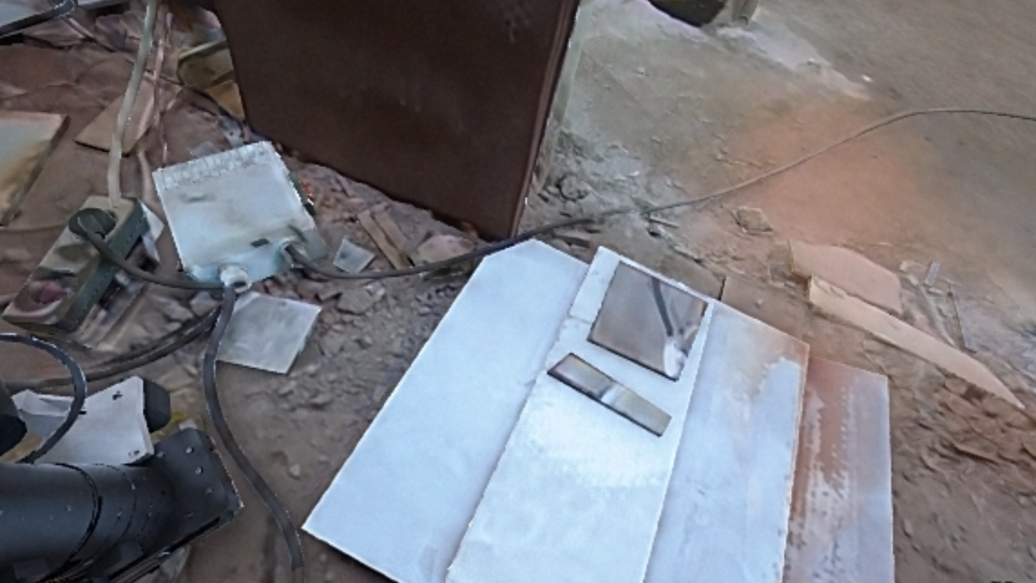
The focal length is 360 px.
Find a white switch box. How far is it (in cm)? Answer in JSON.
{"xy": [241, 247], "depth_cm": 38.8}
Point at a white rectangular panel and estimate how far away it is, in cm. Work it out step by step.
Pixel: (605, 498)
Edges: (518, 419), (666, 487)
Size in the image = sqrt((666 - 518)**2 + (487 - 419)**2) = 163 px
Physical size ~ 16.1 cm
Distance from the camera = focal length * physical size / size in the image = 360 * 16.1 / 163 = 35.6 cm
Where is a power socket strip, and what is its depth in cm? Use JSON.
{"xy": [95, 299], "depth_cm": 37.1}
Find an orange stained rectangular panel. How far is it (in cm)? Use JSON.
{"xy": [844, 417], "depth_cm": 43.5}
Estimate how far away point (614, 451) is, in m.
0.37
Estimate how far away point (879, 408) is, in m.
0.44
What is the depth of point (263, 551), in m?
0.32
